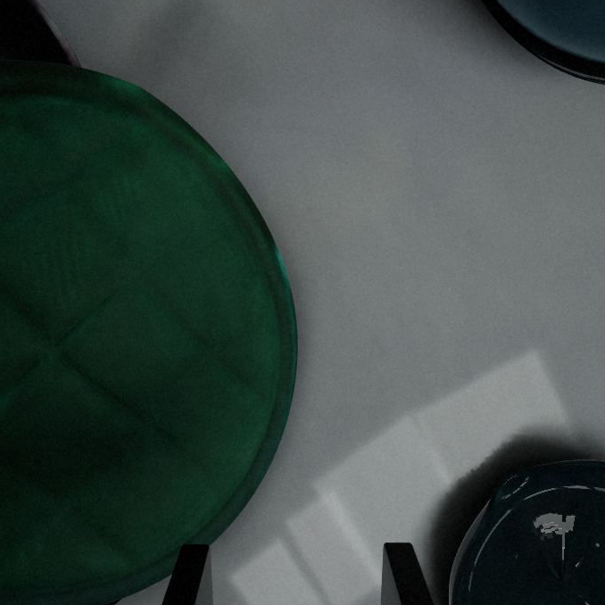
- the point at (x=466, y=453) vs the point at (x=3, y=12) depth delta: 2.0 inches
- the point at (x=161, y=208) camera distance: 6.4 inches
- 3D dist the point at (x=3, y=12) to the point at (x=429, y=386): 9.6 inches
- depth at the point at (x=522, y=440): 9.1 inches
